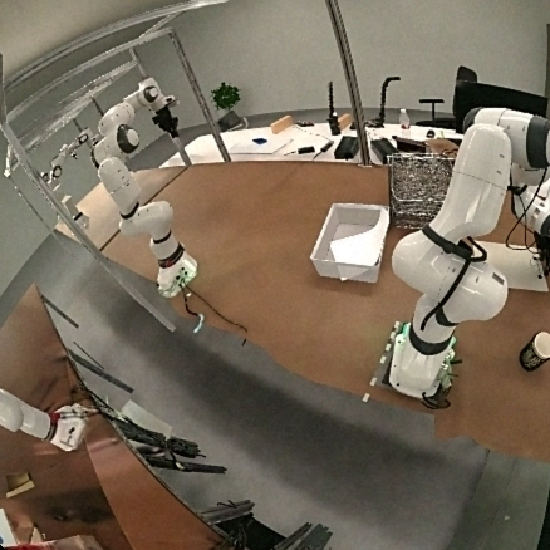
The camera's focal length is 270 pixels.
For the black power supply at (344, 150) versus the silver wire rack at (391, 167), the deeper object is the black power supply.
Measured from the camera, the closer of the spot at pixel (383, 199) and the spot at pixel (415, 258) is the spot at pixel (415, 258).
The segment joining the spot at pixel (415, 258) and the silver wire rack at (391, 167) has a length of seventy-three centimetres.
